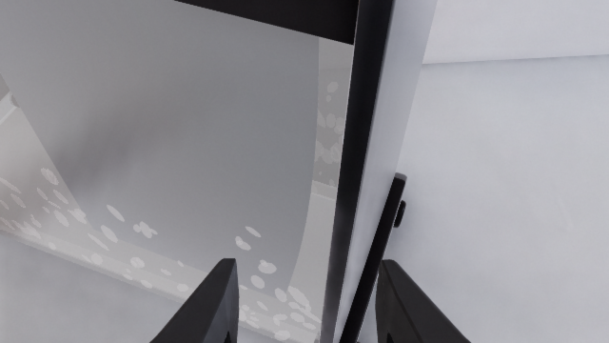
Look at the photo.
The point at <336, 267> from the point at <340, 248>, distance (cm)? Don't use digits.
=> One centimetre.
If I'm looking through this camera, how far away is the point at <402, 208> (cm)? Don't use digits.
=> Twenty-three centimetres.
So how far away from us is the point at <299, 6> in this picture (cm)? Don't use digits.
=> Eight centimetres.
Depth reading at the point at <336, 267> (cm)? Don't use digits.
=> Twelve centimetres.
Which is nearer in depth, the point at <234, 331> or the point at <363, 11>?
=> The point at <363, 11>.
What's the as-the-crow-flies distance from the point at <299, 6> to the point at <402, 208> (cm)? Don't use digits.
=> Sixteen centimetres.
